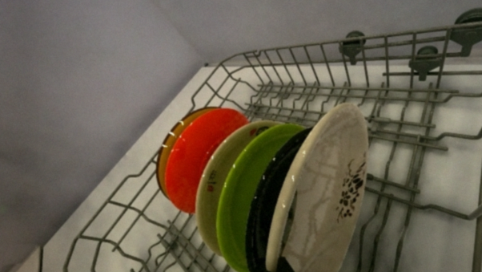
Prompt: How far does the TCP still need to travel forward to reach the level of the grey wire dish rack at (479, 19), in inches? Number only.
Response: 5.9

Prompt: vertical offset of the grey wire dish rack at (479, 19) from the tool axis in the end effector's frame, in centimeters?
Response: up 12.4

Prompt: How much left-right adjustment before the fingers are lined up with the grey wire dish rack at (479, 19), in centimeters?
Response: right 20.6

